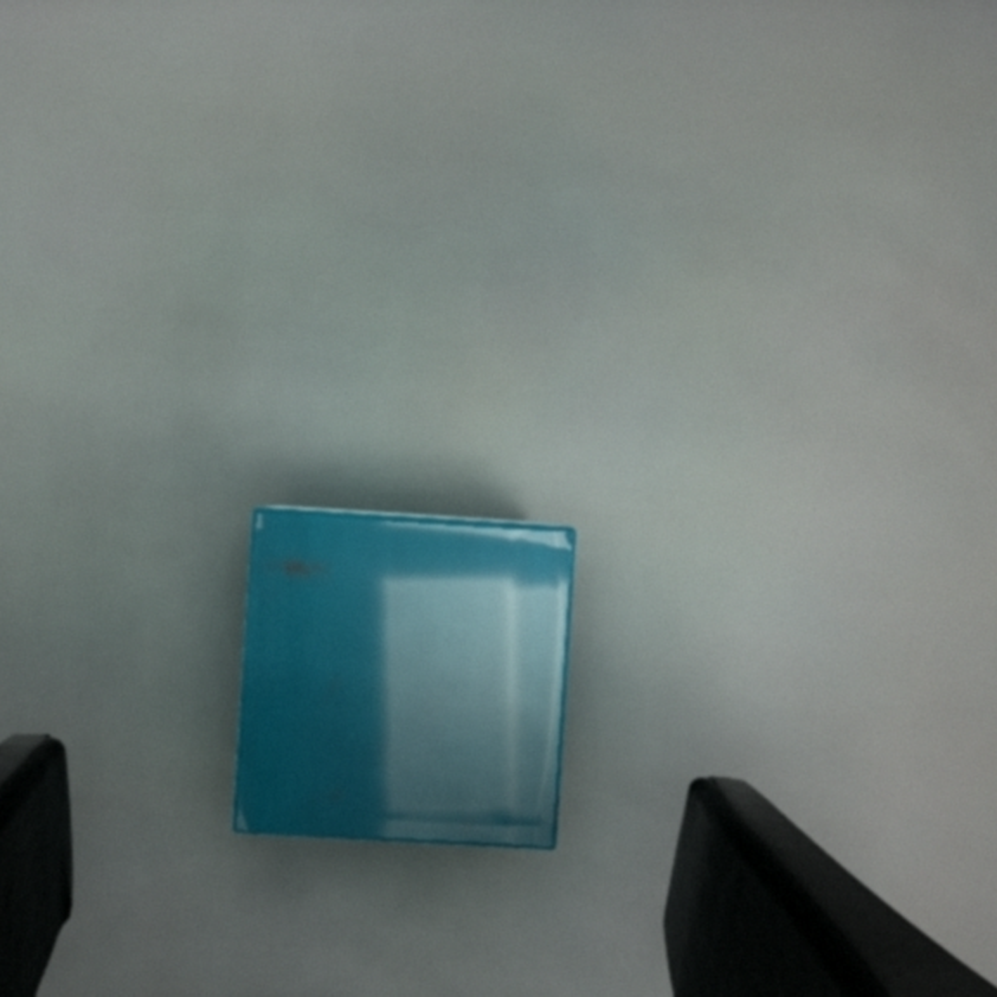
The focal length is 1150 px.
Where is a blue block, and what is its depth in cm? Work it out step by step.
Location: (464, 648)
Endpoints: (393, 842), (414, 514)
Size in pixels = sqrt((414 - 393)^2 + (842 - 514)^2) = 329 px
Physical size: about 4.0 cm
Distance = focal length * physical size / size in pixels = 1150 * 4.0 / 329 = 14.0 cm
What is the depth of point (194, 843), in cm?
17.7
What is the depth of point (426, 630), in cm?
13.8
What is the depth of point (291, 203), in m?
0.177
